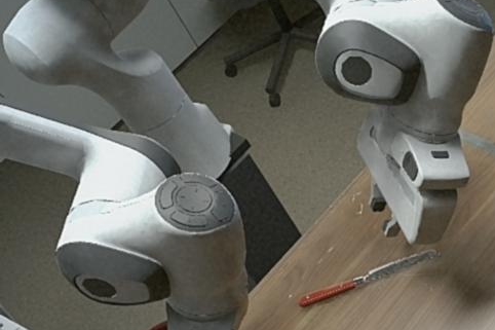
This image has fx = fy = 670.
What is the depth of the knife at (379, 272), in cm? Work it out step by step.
Physical size ≈ 21.0 cm
Opposite edges: (298, 303), (438, 250)
Size in the image = sqrt((438 - 298)^2 + (303 - 250)^2) = 150 px
Depth = focal length * physical size / size in the image = 670 * 21.0 / 150 = 93.8 cm
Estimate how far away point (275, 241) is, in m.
1.353
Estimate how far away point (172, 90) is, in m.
1.075
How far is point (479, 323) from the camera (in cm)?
85.2
